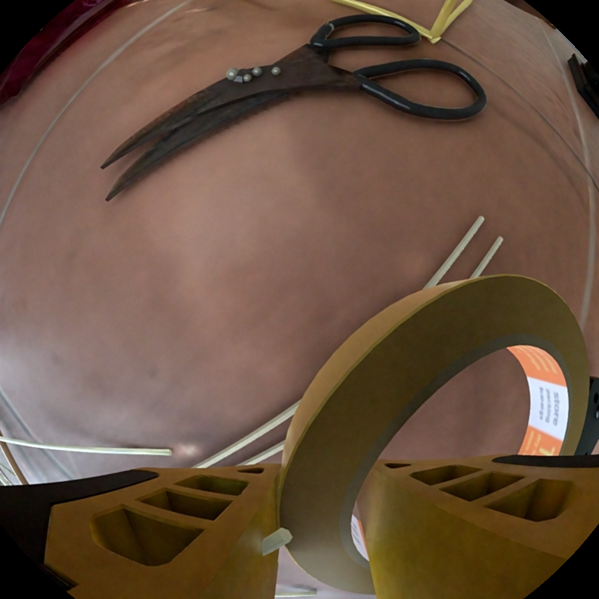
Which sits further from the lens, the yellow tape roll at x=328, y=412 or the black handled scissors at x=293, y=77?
The black handled scissors
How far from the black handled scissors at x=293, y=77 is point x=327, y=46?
About 4.1 cm
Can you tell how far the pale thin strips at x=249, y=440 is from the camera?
About 8.8 cm
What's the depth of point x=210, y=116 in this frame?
About 9.0 cm
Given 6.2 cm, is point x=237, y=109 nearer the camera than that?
No
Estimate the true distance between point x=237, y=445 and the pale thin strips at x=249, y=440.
About 0.6 cm
